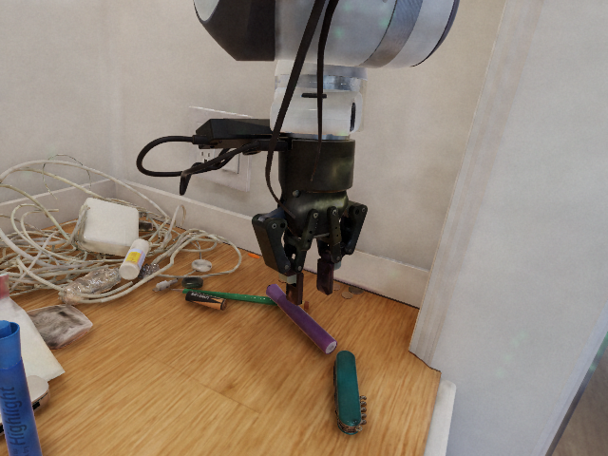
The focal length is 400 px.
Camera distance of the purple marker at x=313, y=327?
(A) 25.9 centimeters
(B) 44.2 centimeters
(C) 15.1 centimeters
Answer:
B
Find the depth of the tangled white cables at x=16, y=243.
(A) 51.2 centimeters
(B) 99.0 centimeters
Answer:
A
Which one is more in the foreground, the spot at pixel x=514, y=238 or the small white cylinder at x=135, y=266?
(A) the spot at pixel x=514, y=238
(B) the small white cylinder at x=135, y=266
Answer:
A
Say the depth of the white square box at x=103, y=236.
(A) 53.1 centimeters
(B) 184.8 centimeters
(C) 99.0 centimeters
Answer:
A
